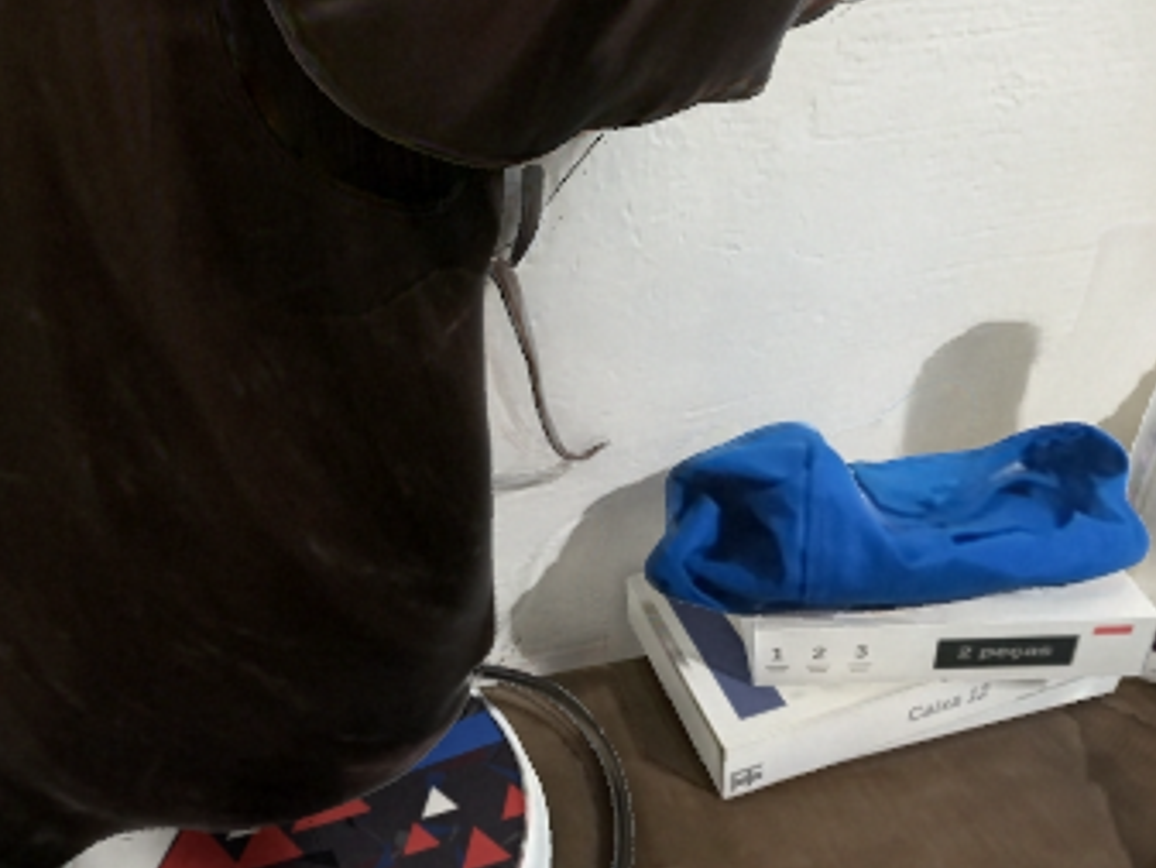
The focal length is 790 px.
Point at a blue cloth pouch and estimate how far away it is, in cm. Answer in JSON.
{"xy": [790, 547], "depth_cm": 25.4}
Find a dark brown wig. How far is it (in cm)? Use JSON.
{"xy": [296, 22], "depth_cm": 9.8}
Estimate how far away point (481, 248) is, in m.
0.174
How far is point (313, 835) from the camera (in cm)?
24.3
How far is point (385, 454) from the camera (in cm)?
16.2
